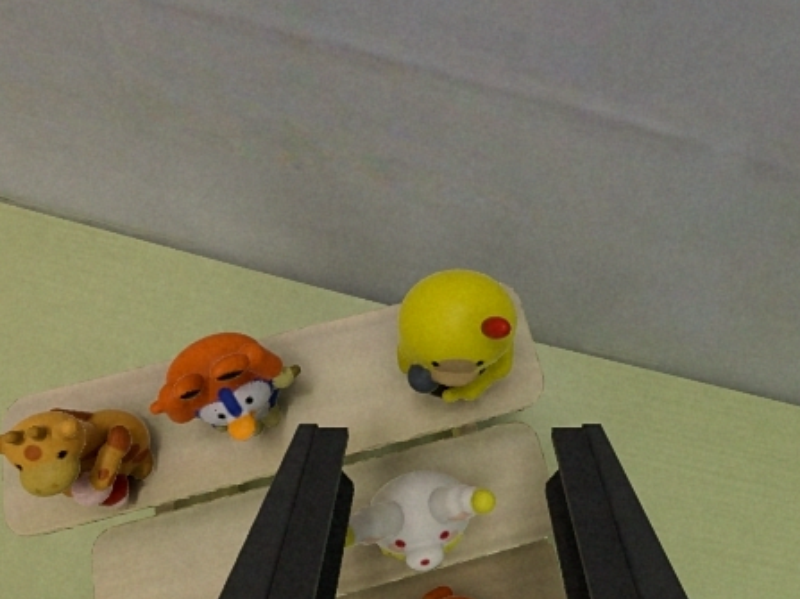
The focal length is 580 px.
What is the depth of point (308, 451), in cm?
13.3
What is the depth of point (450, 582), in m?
0.292
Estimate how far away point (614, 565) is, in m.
0.107
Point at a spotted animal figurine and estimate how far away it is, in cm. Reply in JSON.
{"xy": [70, 467], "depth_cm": 16.9}
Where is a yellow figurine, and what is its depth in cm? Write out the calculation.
Position in the image: (471, 351)
Edges: (399, 336), (513, 336)
Size in pixels = 513 − 399 = 114 px
Actual size ≈ 3.6 cm
Depth = focal length × actual size / size in pixels = 580 × 3.6 / 114 = 18.3 cm
